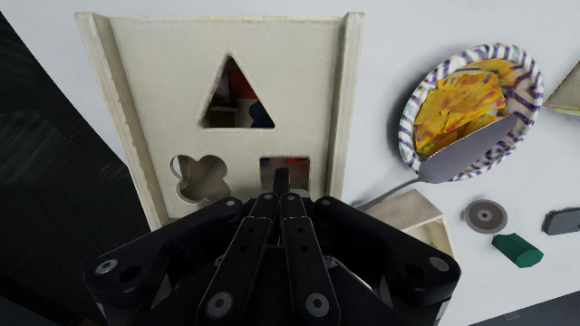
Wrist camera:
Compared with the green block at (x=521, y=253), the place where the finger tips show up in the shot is higher.
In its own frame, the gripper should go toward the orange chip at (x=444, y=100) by 169mm to the right and 52mm up.
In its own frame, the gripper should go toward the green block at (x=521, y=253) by 352mm to the right and 168mm down.
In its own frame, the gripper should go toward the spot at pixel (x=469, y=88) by 201mm to the right and 63mm up.
